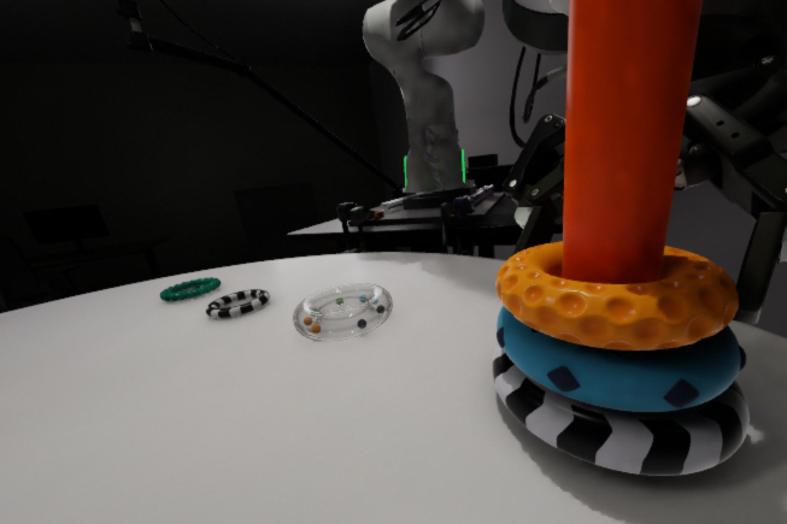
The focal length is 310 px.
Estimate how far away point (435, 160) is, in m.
0.688
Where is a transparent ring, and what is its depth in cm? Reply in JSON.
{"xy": [323, 304], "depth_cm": 27.9}
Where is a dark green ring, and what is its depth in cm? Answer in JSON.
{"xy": [213, 286], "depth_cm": 39.8}
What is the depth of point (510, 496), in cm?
11.7
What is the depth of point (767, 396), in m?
0.149
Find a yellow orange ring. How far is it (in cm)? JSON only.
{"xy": [544, 301], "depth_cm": 11.3}
